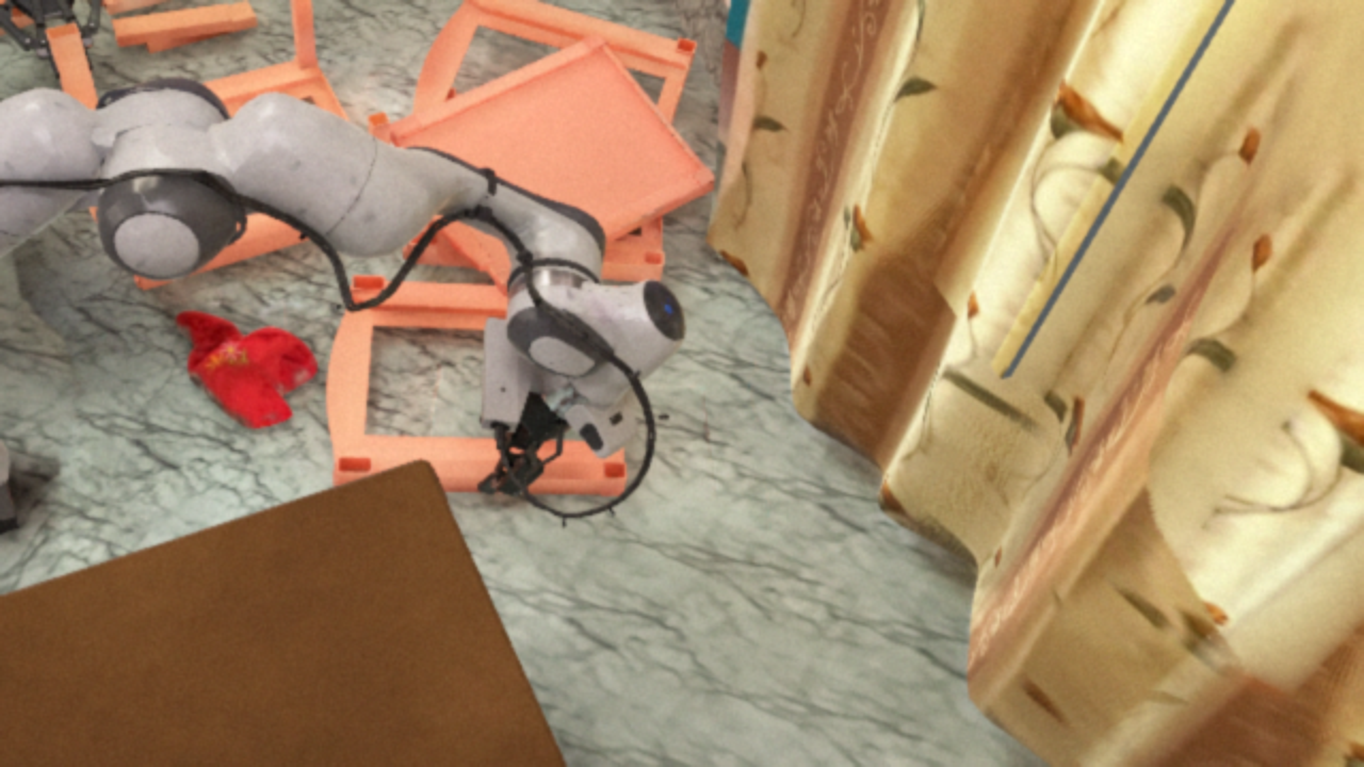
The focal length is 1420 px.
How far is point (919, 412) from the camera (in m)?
1.548
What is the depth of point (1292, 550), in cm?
109.0
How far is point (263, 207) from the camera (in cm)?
123.6
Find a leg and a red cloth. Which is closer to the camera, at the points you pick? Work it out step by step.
Leg: at (244, 9), depth ≈ 204.5 cm
Red cloth: at (246, 384), depth ≈ 168.1 cm
Depths: 168.1 < 204.5
Answer: red cloth
